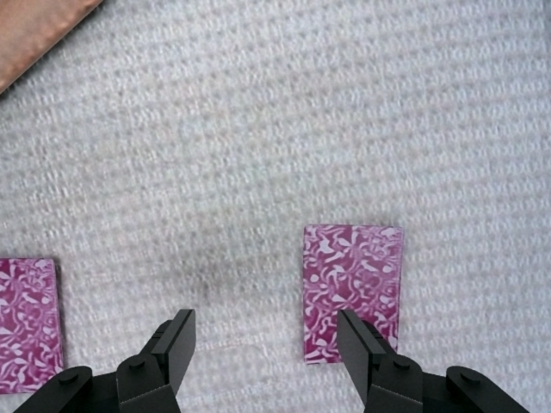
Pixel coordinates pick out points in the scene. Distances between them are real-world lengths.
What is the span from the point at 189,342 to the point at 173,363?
0.074 feet

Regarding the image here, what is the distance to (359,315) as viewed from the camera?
16.3 centimetres

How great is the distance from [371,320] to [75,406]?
149mm

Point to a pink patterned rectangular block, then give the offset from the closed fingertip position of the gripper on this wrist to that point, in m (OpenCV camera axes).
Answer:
[3,338], offset (-0.164, 0.021, 0.019)

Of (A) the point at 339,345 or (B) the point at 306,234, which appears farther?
(B) the point at 306,234

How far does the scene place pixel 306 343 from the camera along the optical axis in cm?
15.9

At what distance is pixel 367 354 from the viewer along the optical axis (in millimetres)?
96

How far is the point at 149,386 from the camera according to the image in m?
0.074

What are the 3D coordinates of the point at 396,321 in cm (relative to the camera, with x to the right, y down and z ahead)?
(7.4, 7.0, 16.2)

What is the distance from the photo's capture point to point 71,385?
0.074 metres

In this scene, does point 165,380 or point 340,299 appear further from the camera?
point 340,299

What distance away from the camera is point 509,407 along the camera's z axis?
7.3cm

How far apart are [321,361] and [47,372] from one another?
172 mm

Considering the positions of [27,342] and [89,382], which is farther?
[27,342]

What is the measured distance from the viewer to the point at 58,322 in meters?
0.152

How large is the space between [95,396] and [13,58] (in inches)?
6.54

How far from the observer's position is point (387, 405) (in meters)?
0.066

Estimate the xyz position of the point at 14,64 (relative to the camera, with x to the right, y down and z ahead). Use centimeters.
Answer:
(-13.8, -7.6, 12.9)
